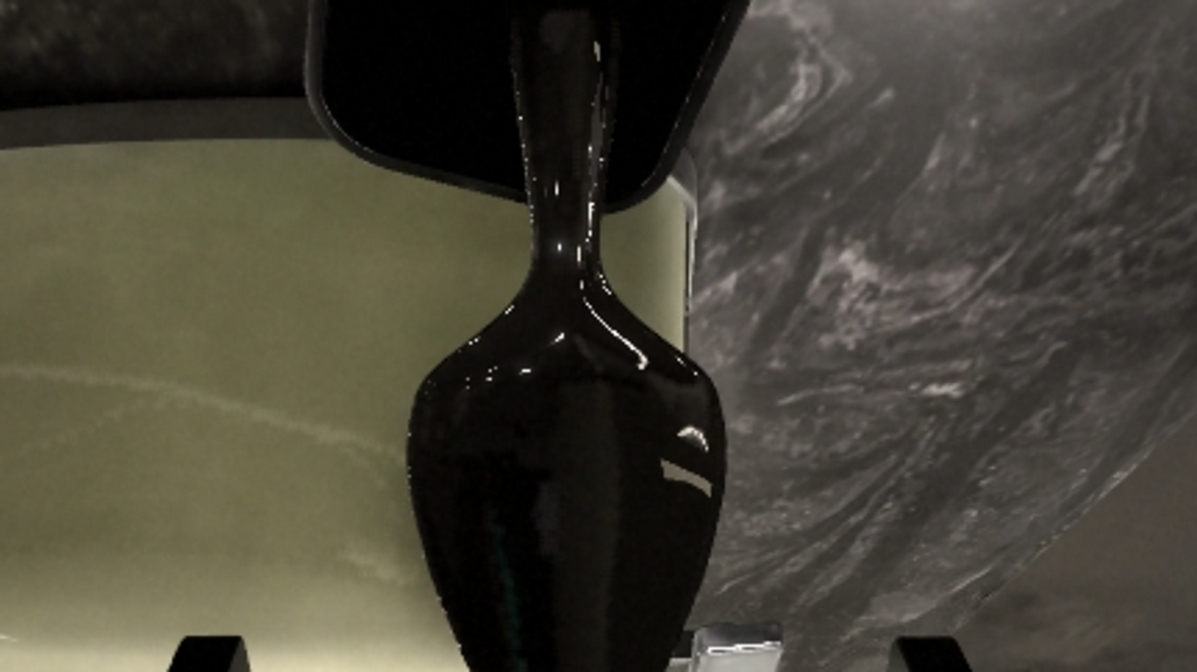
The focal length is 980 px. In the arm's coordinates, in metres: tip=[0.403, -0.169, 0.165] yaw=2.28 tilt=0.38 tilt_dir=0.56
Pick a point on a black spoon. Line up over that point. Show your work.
Black spoon: pixel (612, 537)
Where the gripper would land: (582, 285)
Error right in the image ≈ 0.007 m
Error up in the image ≈ -0.035 m
Image right, in the arm's axes = (cos(yaw), sin(yaw)) = (cos(2.28), sin(2.28)) = (-0.651, 0.759)
Image up, in the arm's axes = (-sin(yaw), cos(yaw)) = (-0.759, -0.651)
Move = error right × image right + error up × image up = 0.007 × (-0.651, 0.759) + (-0.035) × (-0.759, -0.651) = (0.022, 0.028) m
New position = tip + move = (0.403, -0.169) + (0.022, 0.028) = (0.425, -0.141) m
Length of the move = √(0.022² + 0.028²) = 0.036 m
Lined up before the move (within 0.02 m)? 0.036 ≥ 0.02, so no
